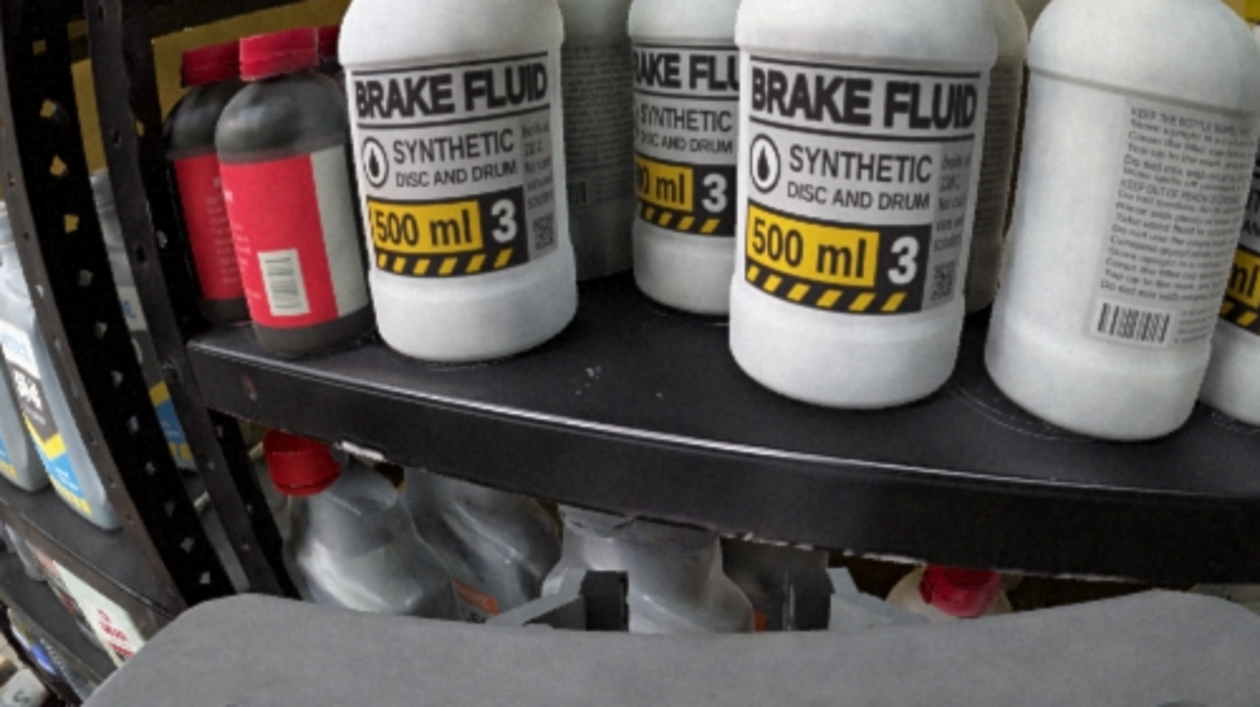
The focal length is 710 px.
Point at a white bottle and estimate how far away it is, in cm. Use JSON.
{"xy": [882, 193], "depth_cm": 17.9}
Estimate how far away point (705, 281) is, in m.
0.261
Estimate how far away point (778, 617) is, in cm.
35.3
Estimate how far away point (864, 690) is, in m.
0.093
